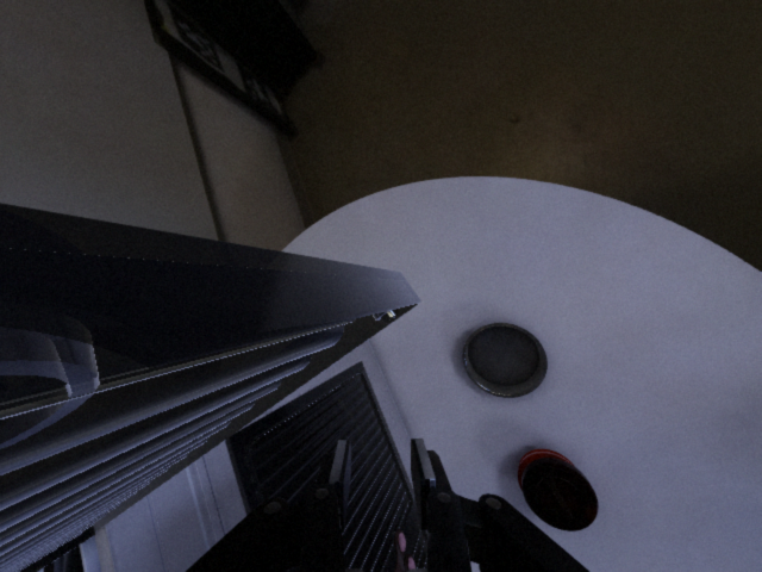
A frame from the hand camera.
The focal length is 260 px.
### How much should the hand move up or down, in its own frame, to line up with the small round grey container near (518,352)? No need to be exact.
Up 2 cm.

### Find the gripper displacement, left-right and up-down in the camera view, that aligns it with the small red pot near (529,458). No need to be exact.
Right 17 cm, then down 10 cm.

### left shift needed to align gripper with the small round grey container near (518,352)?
No.

